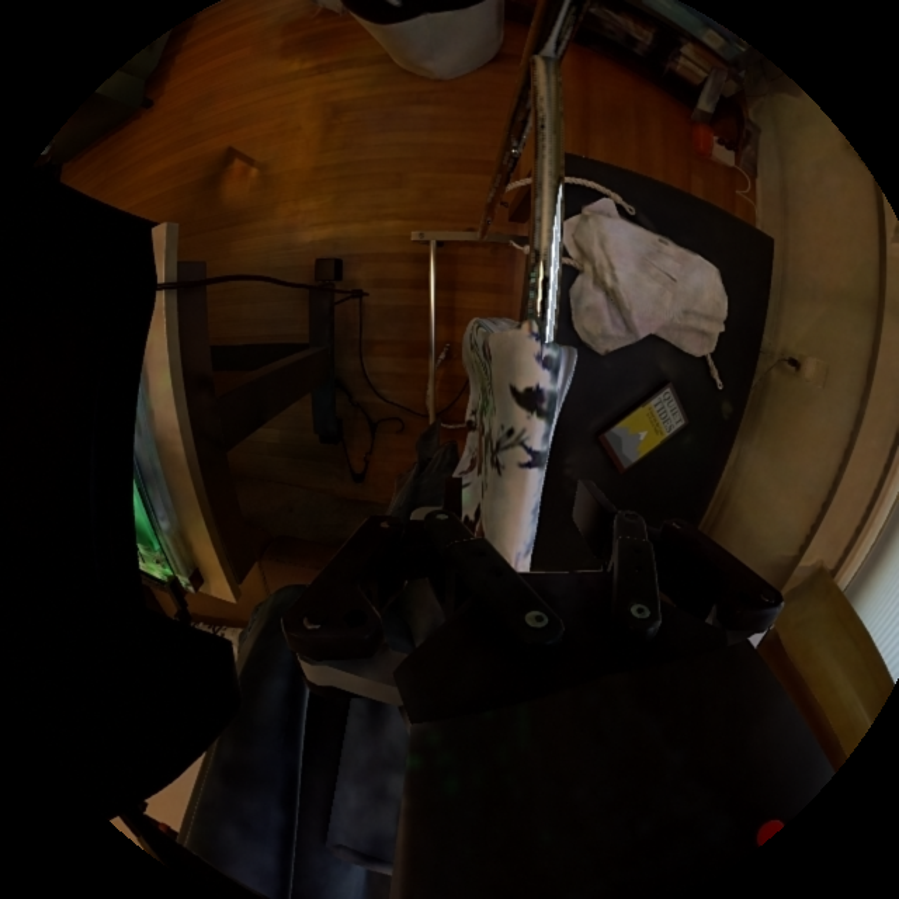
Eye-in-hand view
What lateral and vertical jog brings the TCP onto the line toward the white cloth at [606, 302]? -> 7.7 in right, 5.7 in up
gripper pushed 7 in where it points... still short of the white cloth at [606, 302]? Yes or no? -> yes
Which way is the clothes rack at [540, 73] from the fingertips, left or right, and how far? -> 0.6 in right
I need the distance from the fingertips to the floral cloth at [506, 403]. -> 2.1 in
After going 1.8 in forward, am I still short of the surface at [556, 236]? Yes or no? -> no
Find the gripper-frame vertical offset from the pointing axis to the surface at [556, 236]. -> 5.1 in up
